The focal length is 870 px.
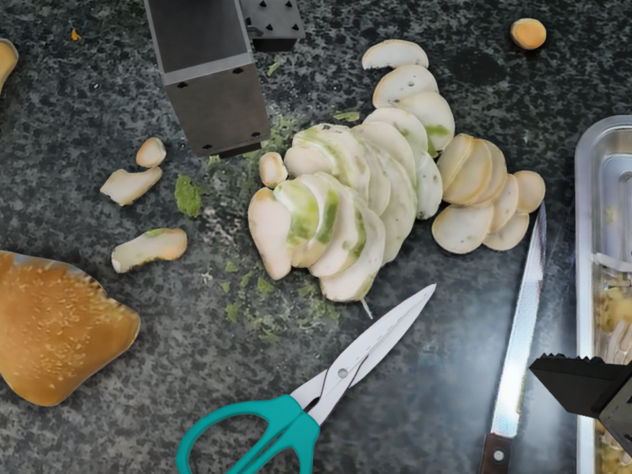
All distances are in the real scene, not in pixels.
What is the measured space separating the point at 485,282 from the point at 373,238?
0.090 meters

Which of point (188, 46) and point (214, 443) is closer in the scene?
point (188, 46)

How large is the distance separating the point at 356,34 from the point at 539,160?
18.1cm

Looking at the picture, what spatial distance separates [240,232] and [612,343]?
27.9 centimetres

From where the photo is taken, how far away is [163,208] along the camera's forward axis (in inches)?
26.52

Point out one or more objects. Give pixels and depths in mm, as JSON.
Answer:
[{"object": "beige food slice", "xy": [457, 147], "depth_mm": 667}, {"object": "brown handled kitchen knife", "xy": [535, 268], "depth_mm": 636}, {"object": "white food slice", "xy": [409, 53], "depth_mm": 703}, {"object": "bread roll", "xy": [28, 332], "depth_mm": 583}]

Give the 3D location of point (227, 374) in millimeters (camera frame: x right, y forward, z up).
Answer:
(-64, 629, -98)

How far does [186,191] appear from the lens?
26.58 inches

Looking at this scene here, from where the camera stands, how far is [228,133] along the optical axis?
0.461 meters

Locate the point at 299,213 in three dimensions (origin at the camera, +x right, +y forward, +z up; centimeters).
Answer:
(-1.2, 64.0, 1.7)

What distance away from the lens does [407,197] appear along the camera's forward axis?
0.639m

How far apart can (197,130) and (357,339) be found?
23.6 centimetres

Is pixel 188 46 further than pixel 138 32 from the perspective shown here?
No

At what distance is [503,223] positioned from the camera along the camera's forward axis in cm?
64.4

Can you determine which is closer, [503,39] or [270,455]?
[270,455]

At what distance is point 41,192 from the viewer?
0.683 meters

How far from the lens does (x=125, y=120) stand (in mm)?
700

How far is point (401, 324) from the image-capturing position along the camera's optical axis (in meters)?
0.631
